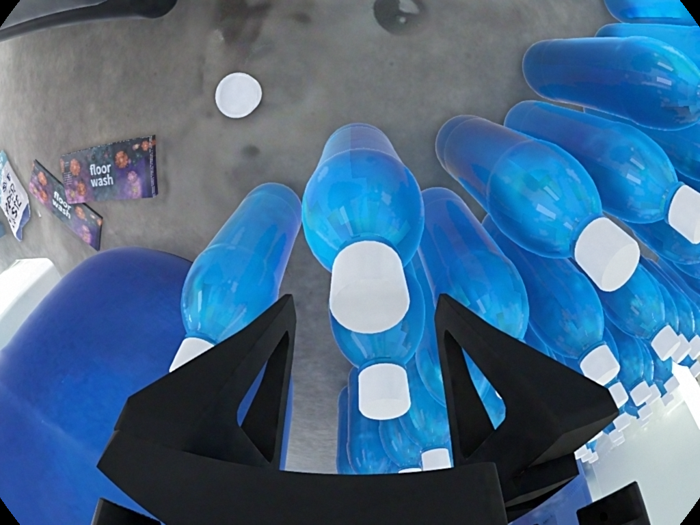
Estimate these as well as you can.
The direct distance between the blue bottle at (x=509, y=160) and pixel (x=411, y=475) works out to 0.182 m.
Between pixel (x=614, y=130) and pixel (x=132, y=320), the distance is 0.481 m.
Measured point to point, the small white disc at (x=238, y=96) and pixel (x=158, y=304) are 0.259 m apart.
The small white disc at (x=238, y=96) and the blue bottle at (x=509, y=160) differ in depth, and the closer of them is the blue bottle.
Looking through the camera, pixel (x=158, y=304) is about 0.292 m away.
Of pixel (x=411, y=475) and pixel (x=102, y=448), the one farther from the camera is pixel (x=102, y=448).
Straight-line distance, pixel (x=375, y=341) to pixel (x=102, y=448): 0.257 m.
The camera is separated from pixel (x=375, y=341) by 0.178 m.
